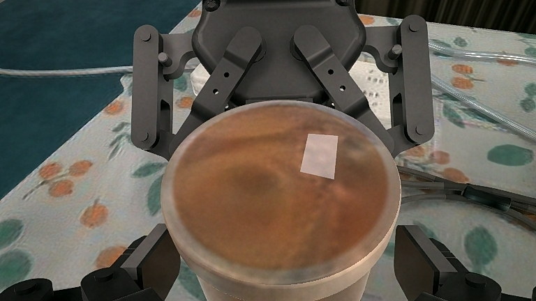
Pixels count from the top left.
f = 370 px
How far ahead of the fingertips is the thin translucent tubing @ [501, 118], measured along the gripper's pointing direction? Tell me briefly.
Still 23.2 cm.

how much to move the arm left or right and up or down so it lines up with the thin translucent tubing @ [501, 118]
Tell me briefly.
21.2 cm right and 2.4 cm up should do it.

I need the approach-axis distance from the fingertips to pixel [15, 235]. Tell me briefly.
13.2 cm along the approach axis.

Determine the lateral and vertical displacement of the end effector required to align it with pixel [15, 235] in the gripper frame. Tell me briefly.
Move the gripper 22.3 cm left and 6.3 cm down.

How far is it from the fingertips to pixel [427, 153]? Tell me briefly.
About 24.5 cm.

